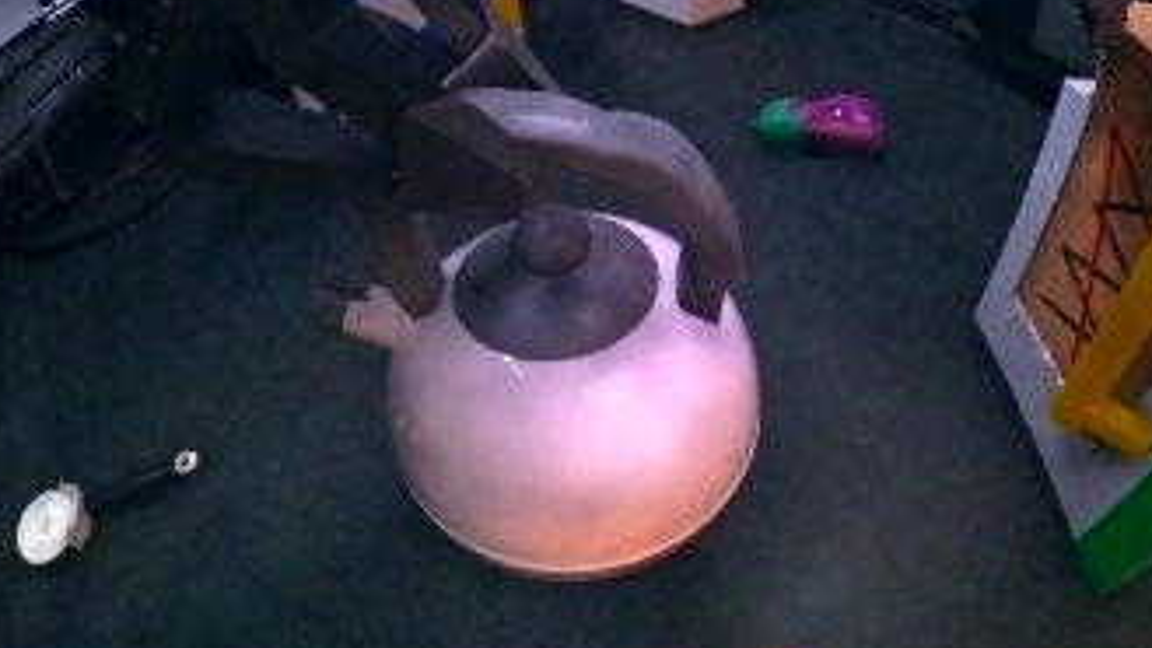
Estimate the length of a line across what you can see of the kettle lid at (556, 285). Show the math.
Real size ≈ 5.4 cm
Edges: (476, 340), (634, 234)
Size in the image = √((634 − 476)² + (340 − 234)²) = 190 px
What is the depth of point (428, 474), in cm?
17.7
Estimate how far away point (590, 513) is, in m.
0.16
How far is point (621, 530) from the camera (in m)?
0.17
